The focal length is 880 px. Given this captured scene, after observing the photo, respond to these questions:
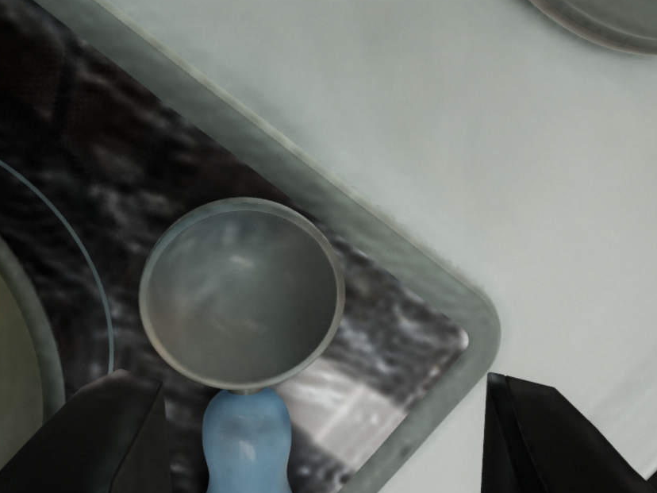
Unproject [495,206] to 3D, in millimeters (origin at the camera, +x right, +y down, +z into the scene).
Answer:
(34, -8, 179)

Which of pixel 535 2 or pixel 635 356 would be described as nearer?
pixel 535 2

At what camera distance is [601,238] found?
180mm

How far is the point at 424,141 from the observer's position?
176 millimetres

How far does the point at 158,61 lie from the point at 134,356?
0.062m

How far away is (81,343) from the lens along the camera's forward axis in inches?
7.34

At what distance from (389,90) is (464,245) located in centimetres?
3.6

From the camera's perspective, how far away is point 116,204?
17.7 centimetres

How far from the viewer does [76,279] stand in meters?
0.182

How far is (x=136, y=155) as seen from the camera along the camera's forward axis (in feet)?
0.572

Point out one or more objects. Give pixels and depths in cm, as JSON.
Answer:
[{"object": "scoop", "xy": [227, 263], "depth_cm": 17.7}]

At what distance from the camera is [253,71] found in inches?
6.81

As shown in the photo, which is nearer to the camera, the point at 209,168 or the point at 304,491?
the point at 209,168

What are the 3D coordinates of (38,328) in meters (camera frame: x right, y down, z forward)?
(-0.050, 0.014, 0.154)

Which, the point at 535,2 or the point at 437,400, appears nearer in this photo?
the point at 535,2

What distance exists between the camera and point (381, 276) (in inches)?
7.08

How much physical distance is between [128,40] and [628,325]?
11.7cm
